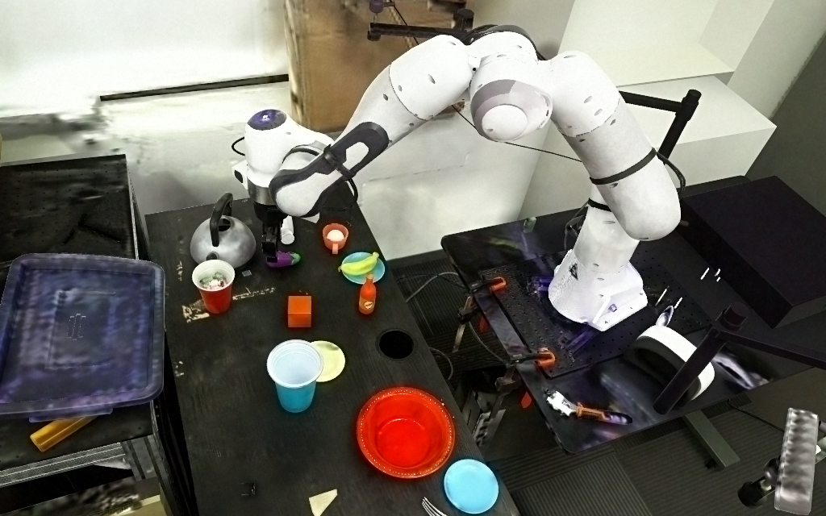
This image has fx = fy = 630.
| width of the red bowl at column 417, row 430 (m) | 0.18 |
| distant one of the silver kettle at column 224, row 243, the dark blue bin lid at column 62, row 302 | silver kettle |
| the red cup at column 219, row 303 real width (m) | 0.07 |
| the red cup at column 219, row 303 camera range (m) | 1.28 |
| the red cup at column 219, row 303 major axis length (m) | 0.11 |
